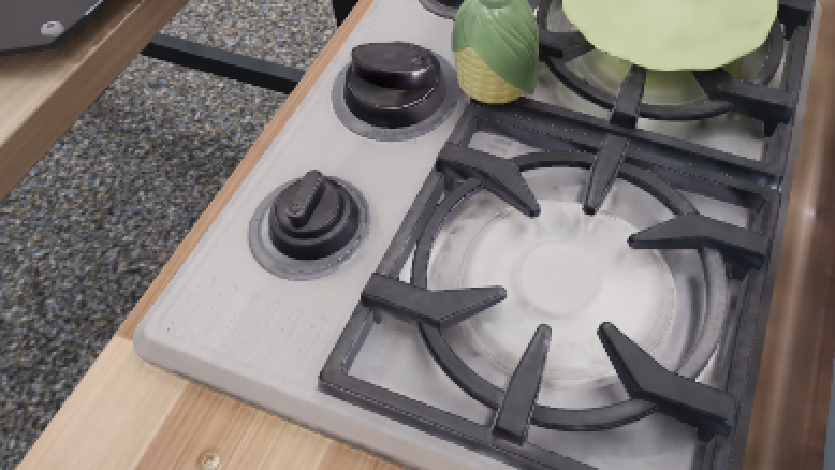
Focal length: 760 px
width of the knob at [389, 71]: 45 mm
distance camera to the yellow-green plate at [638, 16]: 346 mm
